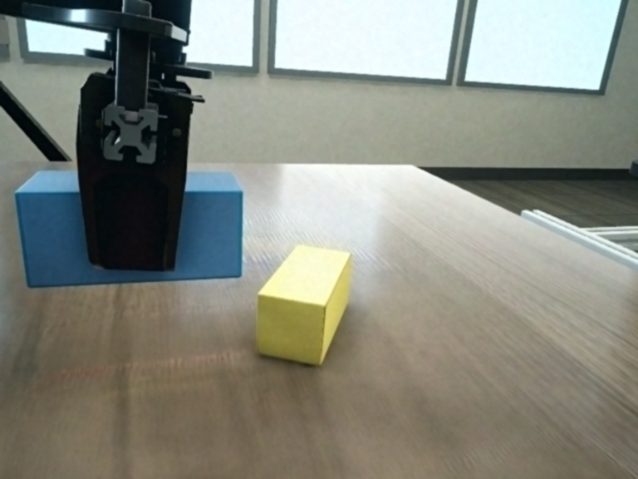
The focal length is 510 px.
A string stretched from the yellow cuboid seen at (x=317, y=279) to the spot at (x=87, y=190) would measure 115 mm.
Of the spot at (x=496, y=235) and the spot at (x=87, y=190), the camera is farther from the spot at (x=496, y=235).
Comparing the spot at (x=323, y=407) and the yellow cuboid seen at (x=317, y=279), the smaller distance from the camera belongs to the spot at (x=323, y=407).
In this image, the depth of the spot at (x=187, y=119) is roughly 122 mm.
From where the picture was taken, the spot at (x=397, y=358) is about 218 mm away.
